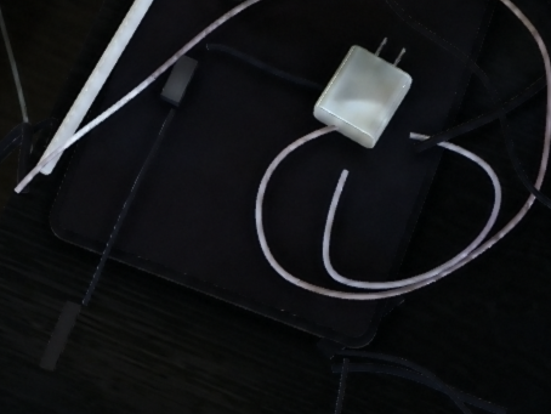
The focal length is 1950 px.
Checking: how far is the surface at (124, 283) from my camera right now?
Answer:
Approximately 114.4 cm.
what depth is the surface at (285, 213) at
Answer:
Approximately 114.4 cm.
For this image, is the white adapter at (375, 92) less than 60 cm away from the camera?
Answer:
No.
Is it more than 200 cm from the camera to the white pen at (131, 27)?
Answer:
No.
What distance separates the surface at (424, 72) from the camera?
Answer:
Approximately 116.8 cm.
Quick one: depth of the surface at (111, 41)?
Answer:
Approximately 116.0 cm.
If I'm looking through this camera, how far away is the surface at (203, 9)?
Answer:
Approximately 117.4 cm.
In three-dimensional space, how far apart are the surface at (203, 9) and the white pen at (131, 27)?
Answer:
Approximately 4.6 cm.
